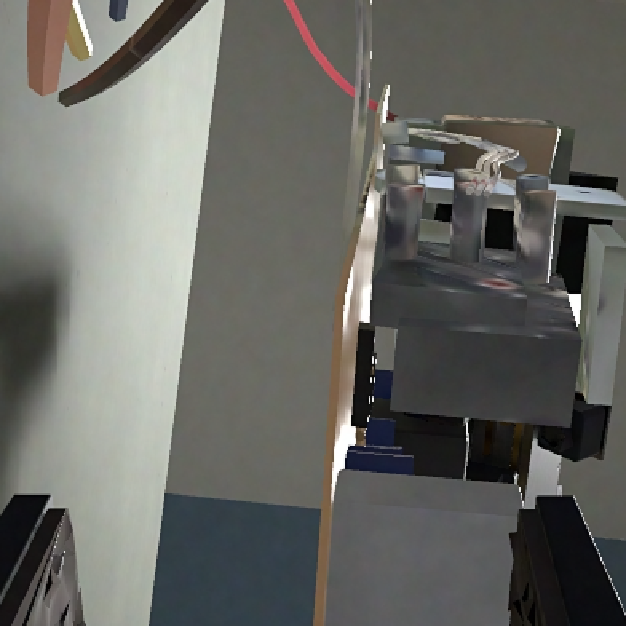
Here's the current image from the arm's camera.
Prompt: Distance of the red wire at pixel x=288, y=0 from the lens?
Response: The depth is 21 in.

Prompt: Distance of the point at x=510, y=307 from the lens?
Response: The depth is 10 in.

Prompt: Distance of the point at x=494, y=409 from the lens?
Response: The depth is 10 in.

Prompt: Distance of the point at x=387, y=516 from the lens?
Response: The depth is 8 in.

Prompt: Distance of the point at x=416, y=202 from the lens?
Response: The depth is 11 in.

